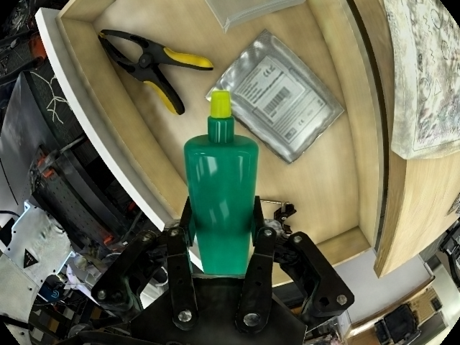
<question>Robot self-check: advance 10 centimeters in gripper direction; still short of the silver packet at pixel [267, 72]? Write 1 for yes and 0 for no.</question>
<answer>1</answer>
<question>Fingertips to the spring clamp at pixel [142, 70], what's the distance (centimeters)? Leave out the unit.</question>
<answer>22.1</answer>
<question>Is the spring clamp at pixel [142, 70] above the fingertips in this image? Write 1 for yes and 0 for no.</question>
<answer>1</answer>
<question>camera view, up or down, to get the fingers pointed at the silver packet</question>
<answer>up</answer>
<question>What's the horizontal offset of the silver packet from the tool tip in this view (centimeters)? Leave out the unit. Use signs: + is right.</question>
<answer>6.0</answer>
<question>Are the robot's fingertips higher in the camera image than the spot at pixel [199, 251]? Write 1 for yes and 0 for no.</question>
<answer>1</answer>
